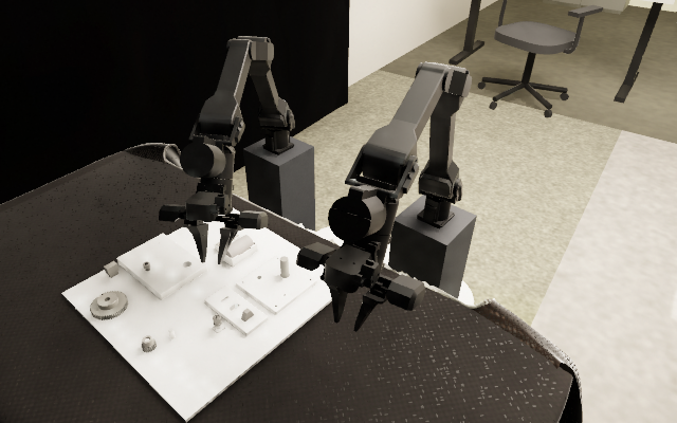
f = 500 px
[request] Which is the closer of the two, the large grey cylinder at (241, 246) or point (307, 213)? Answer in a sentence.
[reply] Of the large grey cylinder at (241, 246) and point (307, 213), the lower depth value goes to the large grey cylinder at (241, 246).
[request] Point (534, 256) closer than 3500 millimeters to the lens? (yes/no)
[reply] yes
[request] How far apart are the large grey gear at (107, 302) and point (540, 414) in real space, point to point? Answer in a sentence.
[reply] Taking depth into account, the large grey gear at (107, 302) and point (540, 414) are 733 millimeters apart.
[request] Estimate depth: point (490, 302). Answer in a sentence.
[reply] Seen from the camera, point (490, 302) lies at a depth of 898 millimeters.
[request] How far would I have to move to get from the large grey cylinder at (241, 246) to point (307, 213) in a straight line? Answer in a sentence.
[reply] The straight-line distance between the large grey cylinder at (241, 246) and point (307, 213) is 525 millimeters.
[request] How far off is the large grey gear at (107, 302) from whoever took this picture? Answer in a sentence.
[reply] Measured from the camera, the large grey gear at (107, 302) is 873 millimeters away.
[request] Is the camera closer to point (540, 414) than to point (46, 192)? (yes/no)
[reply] yes
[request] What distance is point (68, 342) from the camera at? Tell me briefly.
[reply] Point (68, 342) sits 838 millimeters from the camera.
